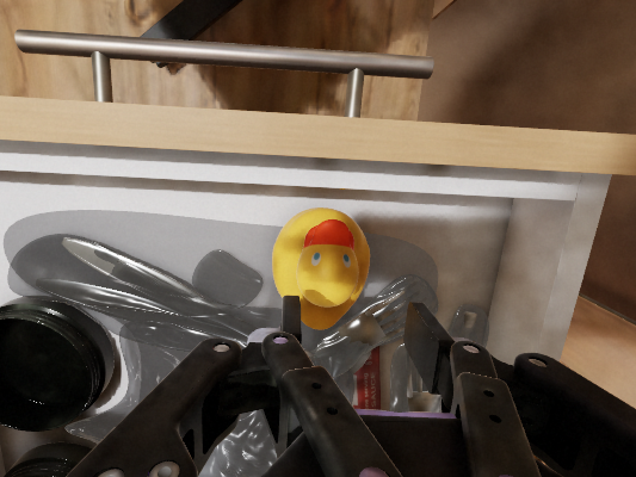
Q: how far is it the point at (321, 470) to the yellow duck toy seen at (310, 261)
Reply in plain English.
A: roughly 12.1 centimetres
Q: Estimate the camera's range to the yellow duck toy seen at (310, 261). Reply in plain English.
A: Close to 18.9 centimetres.
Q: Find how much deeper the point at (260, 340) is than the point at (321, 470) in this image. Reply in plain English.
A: It's 5.2 centimetres farther away.
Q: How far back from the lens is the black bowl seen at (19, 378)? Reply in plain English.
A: Maybe 25.6 centimetres.
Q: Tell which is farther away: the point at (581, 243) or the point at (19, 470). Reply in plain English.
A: The farther one is the point at (19, 470).
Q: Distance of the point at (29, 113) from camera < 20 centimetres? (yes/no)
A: Yes
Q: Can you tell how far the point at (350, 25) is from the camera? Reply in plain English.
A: Depth: 87.3 centimetres.
